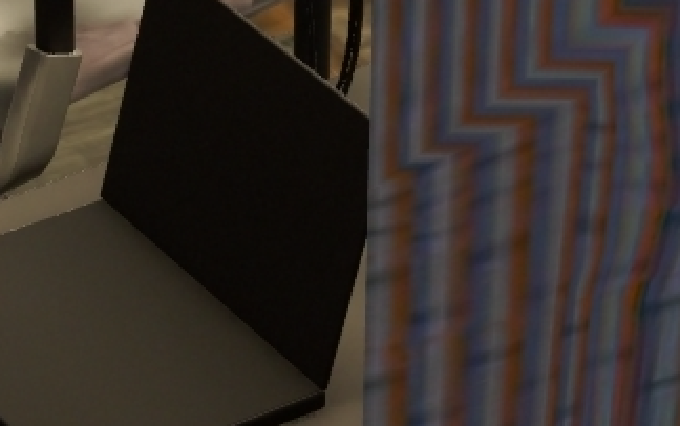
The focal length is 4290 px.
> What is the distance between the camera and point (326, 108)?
Approx. 339 centimetres
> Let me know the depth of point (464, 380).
Approx. 234 centimetres
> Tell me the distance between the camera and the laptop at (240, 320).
Approx. 351 centimetres
